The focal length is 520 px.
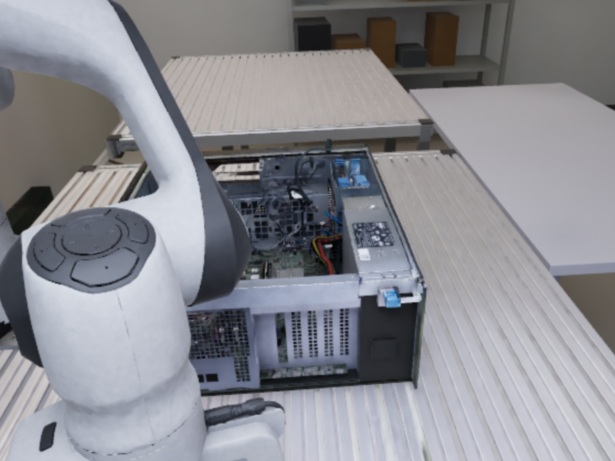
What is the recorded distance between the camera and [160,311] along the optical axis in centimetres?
30.1

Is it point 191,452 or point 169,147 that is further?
point 169,147

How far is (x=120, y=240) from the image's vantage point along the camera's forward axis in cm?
29.8

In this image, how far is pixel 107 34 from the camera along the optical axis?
0.389 m

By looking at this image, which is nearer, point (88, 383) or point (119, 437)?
point (88, 383)

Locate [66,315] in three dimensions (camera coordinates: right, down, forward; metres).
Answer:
(-0.126, 0.045, 0.277)

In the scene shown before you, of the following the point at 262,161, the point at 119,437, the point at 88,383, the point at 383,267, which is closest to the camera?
the point at 88,383

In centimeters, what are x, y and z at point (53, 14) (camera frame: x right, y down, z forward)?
(-17.9, -15.2, 36.6)

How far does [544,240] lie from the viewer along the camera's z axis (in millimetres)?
992

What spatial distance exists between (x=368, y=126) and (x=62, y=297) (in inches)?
55.26

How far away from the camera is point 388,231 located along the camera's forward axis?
0.705 meters

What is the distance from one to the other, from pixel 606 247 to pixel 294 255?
23.05 inches

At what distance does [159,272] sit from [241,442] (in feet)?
0.534

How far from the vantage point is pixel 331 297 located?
0.615 m

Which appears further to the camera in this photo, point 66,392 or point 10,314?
point 10,314

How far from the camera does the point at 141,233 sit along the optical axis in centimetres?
30.5

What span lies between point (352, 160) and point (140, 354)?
70.8 cm

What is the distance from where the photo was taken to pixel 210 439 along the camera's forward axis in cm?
38.8

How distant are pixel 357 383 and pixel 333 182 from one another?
35.0 centimetres

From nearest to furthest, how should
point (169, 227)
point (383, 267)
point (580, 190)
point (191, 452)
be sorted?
point (191, 452) → point (169, 227) → point (383, 267) → point (580, 190)

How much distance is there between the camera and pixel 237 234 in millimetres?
412

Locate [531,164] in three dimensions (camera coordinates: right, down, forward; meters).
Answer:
(0.569, -0.167, 1.305)

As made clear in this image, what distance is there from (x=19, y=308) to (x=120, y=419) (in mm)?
95
